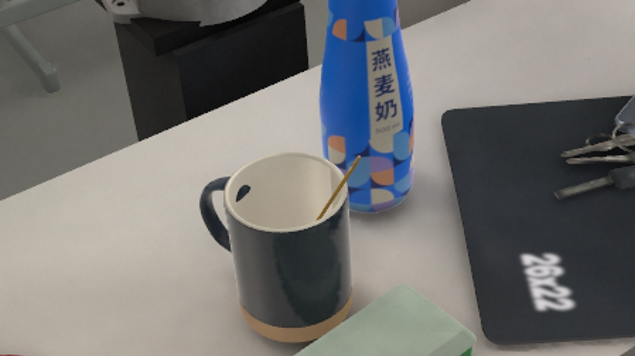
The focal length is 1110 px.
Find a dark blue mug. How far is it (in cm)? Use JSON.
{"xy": [314, 295], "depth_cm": 70.9}
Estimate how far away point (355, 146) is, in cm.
78.4
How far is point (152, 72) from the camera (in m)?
1.084
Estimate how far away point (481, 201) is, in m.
0.825
